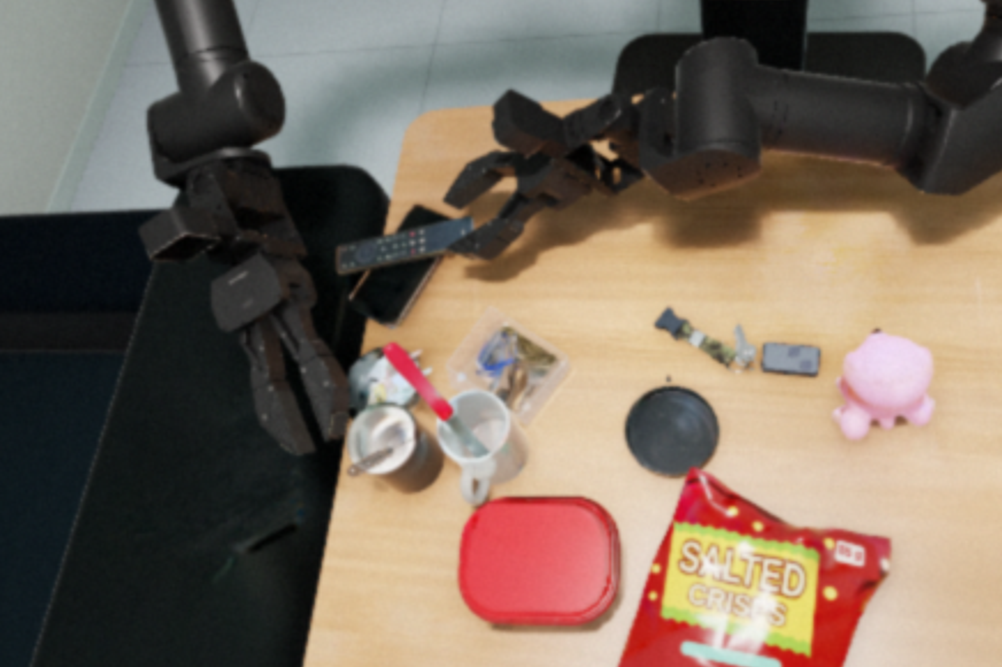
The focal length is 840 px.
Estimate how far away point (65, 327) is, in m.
1.462
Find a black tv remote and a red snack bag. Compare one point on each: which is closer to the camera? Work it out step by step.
Black tv remote: at (424, 247), depth ≈ 104.2 cm
Red snack bag: at (702, 661), depth ≈ 77.6 cm
Comparison: 77.6 < 104.2
Closer: red snack bag
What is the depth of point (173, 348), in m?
1.150
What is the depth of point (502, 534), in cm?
83.8
